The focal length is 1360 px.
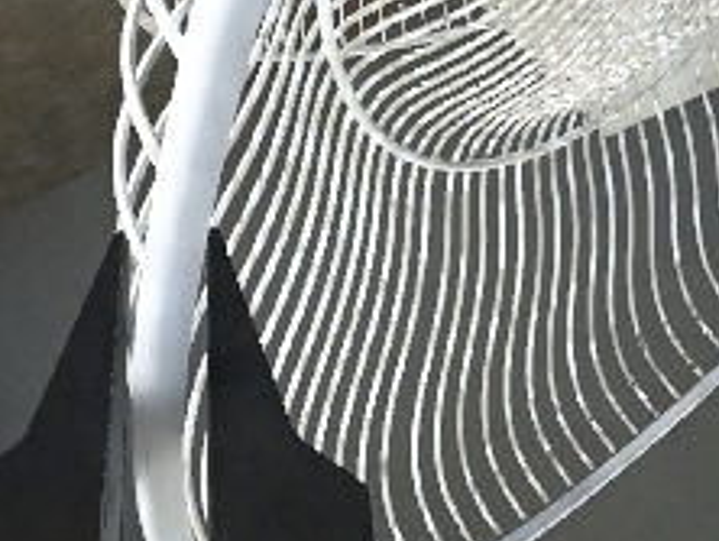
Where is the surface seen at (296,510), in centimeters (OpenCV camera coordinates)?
(-0.5, 1.8, 10.3)

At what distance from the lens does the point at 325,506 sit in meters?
0.104

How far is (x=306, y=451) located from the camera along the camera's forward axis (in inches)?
4.23

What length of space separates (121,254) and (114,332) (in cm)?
1.1

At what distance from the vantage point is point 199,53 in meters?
0.084

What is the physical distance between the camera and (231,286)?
0.123 metres

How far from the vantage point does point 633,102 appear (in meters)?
0.343

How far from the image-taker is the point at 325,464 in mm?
107

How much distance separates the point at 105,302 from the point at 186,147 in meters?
0.034

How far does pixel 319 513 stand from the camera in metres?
0.103

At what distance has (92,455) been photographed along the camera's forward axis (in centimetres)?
10.5

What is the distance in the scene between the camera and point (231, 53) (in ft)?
0.280

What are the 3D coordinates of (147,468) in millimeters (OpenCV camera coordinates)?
(-19, 18, 123)

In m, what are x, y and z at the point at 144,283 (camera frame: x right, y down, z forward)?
(-0.016, 0.001, 0.102)

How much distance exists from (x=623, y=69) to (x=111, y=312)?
207 mm
